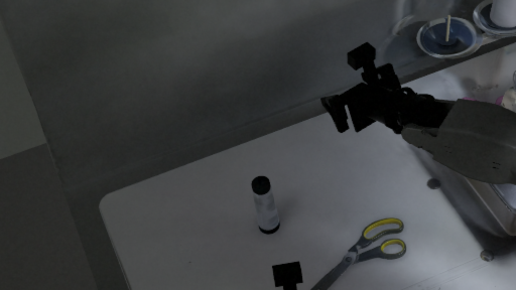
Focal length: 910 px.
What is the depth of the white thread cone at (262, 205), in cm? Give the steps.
Actual span ≈ 3.9 cm
Opposite edges: (255, 207), (275, 202)
Span in the image = √((275 − 255)² + (207 − 202)²) = 21 px
Distance from the camera = focal length × actual span ÷ span in the image = 910 × 3.9 ÷ 21 = 169.0 cm
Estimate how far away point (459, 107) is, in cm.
141.0
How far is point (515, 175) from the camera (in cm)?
135.7
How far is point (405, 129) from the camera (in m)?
1.407
